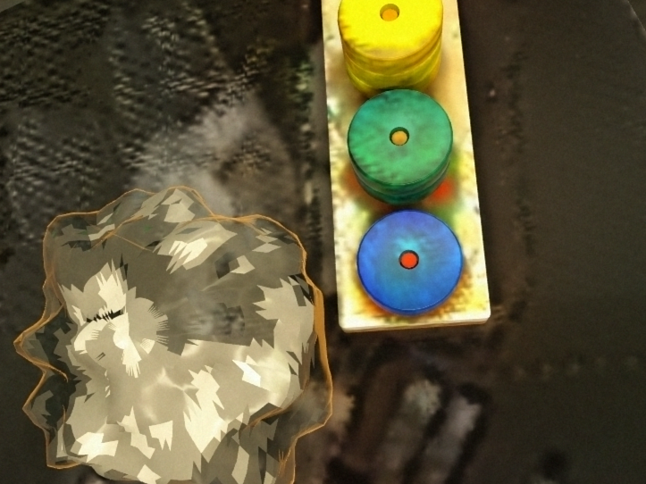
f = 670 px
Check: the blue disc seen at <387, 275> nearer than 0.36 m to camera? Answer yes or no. Yes.
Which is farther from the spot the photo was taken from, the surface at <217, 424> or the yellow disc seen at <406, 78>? The yellow disc seen at <406, 78>.
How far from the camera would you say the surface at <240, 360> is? 0.210 m.
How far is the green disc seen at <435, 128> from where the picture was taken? 0.229 m.
